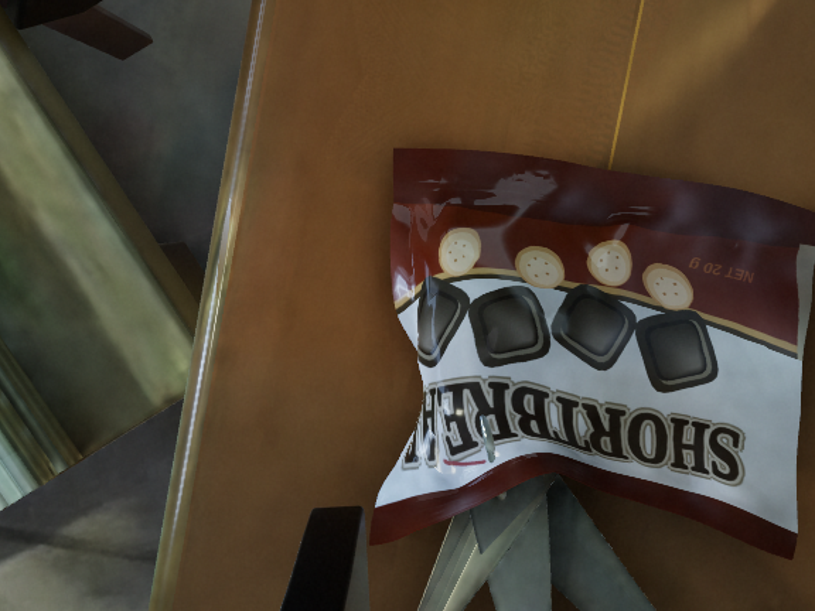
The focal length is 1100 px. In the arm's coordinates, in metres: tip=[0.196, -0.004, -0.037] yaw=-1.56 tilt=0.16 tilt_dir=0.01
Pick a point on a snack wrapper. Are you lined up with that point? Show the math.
Snack wrapper: pixel (551, 283)
Where the gripper would land: (607, 449)
Error right in the image: about -0.010 m
Error up in the image: about 0.033 m
Image right, in the arm's axes = (cos(yaw), sin(yaw)) = (cos(-1.56), sin(-1.56)) = (0.011, -1.000)
Image up, in the arm's axes = (-sin(yaw), cos(yaw)) = (1.000, 0.011)
Move = error right * image right + error up * image up = -0.010 * (0.011, -1.000) + 0.033 * (1.000, 0.011) = (0.033, 0.010) m
Target = tip + move = (0.196, -0.004) + (0.033, 0.010) = (0.229, 0.006) m
Length of the move = sqrt(0.033^2 + 0.010^2) = 0.034 m
Lined up (within 0.02 m)? 0.034 >= 0.02, so no
